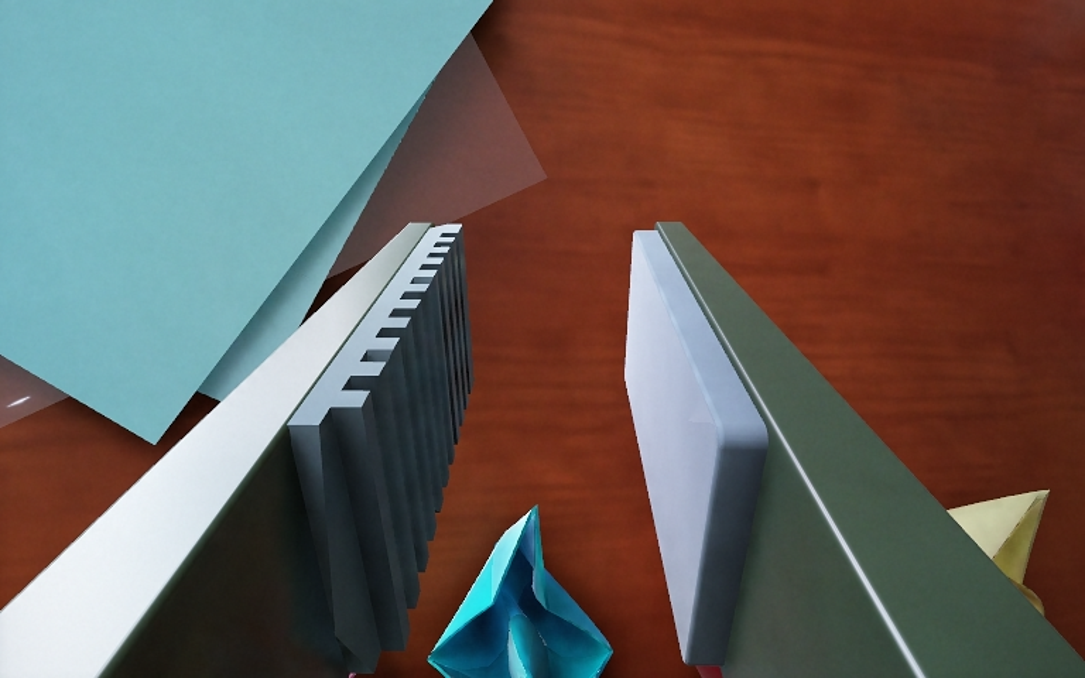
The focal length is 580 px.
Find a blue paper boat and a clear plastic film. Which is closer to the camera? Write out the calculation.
Blue paper boat: at (534, 641), depth ≈ 13.2 cm
Clear plastic film: at (478, 143), depth ≈ 16.5 cm
Depths: 13.2 < 16.5
Closer to the camera: blue paper boat
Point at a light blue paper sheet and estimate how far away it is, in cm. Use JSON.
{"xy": [286, 315], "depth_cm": 14.6}
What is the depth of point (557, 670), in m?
0.14
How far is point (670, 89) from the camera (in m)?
0.18
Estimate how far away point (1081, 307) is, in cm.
20.2
